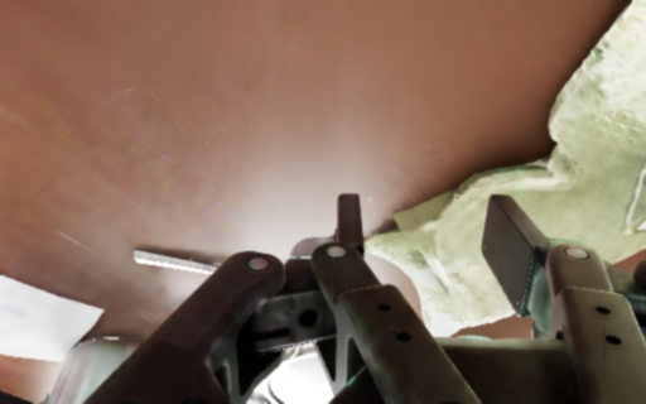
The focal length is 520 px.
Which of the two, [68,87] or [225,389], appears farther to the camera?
[68,87]

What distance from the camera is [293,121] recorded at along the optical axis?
0.310 metres

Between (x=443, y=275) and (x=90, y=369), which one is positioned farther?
(x=90, y=369)

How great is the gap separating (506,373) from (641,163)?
0.248 metres

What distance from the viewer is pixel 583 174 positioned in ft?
0.976

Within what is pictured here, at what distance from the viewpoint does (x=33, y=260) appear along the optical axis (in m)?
0.430

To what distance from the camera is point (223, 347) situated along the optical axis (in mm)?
98

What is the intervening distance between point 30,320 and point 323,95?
15.45 inches

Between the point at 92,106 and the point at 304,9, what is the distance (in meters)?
0.143

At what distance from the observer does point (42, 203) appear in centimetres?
37.5

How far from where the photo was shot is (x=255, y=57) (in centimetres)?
27.8

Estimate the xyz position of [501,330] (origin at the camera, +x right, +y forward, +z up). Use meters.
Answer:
(0.168, 0.485, -0.120)

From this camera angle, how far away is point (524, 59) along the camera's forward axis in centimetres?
27.3

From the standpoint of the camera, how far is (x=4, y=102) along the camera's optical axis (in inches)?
12.11

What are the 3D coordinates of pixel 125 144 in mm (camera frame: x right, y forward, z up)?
(-126, 329, 37)

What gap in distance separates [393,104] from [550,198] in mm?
109

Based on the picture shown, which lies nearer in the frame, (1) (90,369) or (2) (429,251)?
(2) (429,251)
